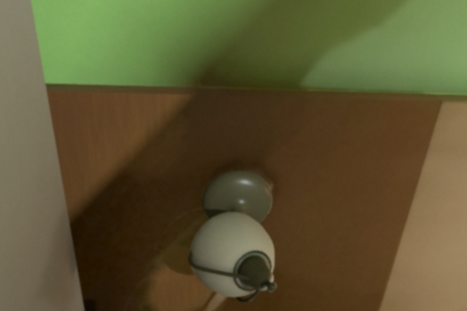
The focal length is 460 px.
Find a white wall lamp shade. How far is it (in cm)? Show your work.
Position in the image: (239, 266)
Edge pixels: (215, 215), (250, 300)
Size in the image = √((250 − 215)² + (300 − 215)²) = 92 px
Real size ≈ 12.0 cm
Distance = focal length × real size / size in the image = 460 × 12.0 / 92 = 60.0 cm
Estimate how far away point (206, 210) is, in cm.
69.8
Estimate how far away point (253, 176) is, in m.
0.68
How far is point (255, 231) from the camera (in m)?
0.59
